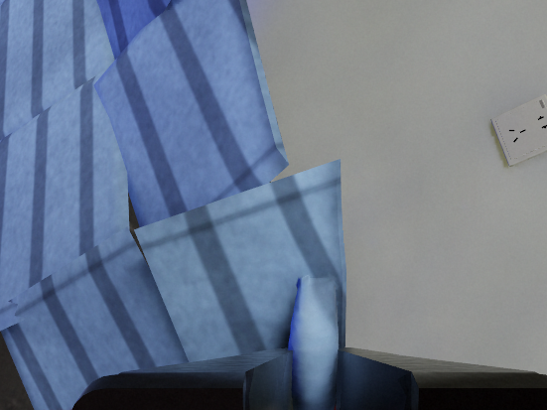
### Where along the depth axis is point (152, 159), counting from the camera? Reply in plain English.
0.204 metres.

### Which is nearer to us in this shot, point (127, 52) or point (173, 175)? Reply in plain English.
That's point (173, 175).

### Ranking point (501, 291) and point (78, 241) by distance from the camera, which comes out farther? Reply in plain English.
Point (501, 291) is further.

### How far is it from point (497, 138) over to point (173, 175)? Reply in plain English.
Close to 0.832 metres.

